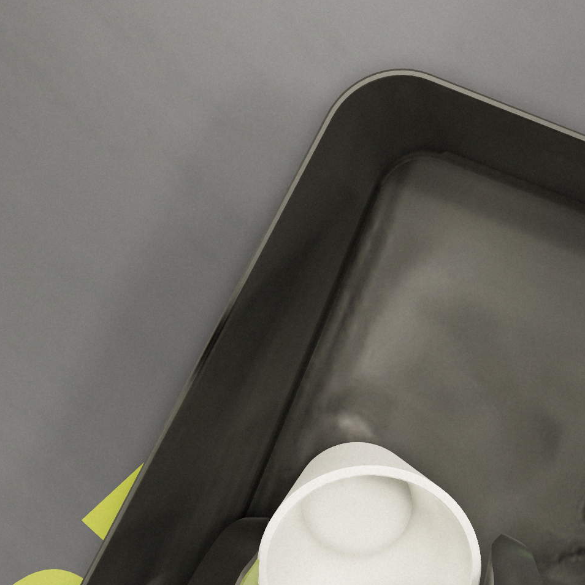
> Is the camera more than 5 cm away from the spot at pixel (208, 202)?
Yep
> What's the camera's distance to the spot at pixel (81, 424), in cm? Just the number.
13.2
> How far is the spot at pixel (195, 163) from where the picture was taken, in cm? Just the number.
12.4
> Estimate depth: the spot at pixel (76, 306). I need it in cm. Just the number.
12.8
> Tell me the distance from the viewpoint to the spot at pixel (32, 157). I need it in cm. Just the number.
12.3
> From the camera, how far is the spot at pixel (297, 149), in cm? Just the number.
12.3
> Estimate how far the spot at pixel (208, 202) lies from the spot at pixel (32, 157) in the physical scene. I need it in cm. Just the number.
3.5
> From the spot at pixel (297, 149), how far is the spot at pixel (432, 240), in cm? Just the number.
3.1
